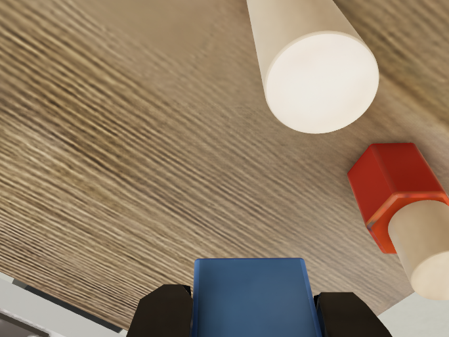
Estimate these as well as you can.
**Which way, up or down in its own camera frame, should the end effector shift to point directly at the tall natural wood cylinder at pixel [323, 92]?
(A) down
(B) up**
B

**does the gripper need to shift right to line up with the short natural wood cylinder at pixel [448, 269]
(A) No
(B) Yes**
B

**does the gripper need to shift left to line up with the tall natural wood cylinder at pixel [323, 92]
(A) No
(B) Yes**
A

**Tell me how much farther the gripper must advance to line up with the short natural wood cylinder at pixel [448, 269].
(A) 24 mm
(B) 51 mm
(C) 234 mm
(D) 109 mm**
B

**what sideways move puts the gripper in line with the red hexagonal block at pixel [409, 171]?
(A) 79 mm right
(B) 79 mm left**
A

